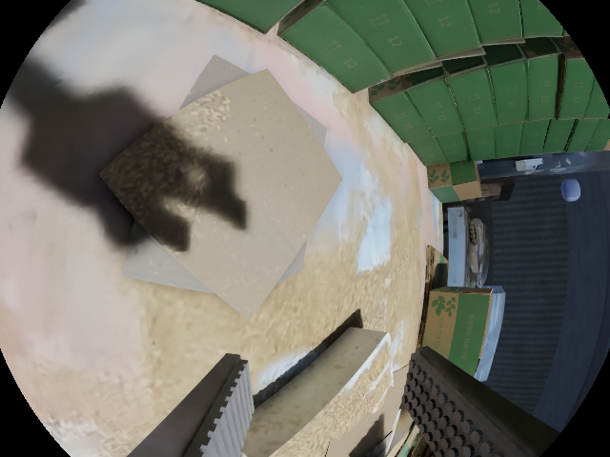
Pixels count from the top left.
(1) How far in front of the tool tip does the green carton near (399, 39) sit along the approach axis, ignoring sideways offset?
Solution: 15 cm
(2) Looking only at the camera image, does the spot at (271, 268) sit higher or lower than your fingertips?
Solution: higher
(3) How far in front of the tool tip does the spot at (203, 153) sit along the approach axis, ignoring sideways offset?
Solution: 10 cm
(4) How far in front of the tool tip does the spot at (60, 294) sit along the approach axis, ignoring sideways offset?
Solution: 3 cm
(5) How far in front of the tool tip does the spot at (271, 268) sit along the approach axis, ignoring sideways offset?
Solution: 15 cm
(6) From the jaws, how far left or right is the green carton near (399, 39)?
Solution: right 13 cm
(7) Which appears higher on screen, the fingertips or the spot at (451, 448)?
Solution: the fingertips
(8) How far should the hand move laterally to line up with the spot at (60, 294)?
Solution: left 18 cm
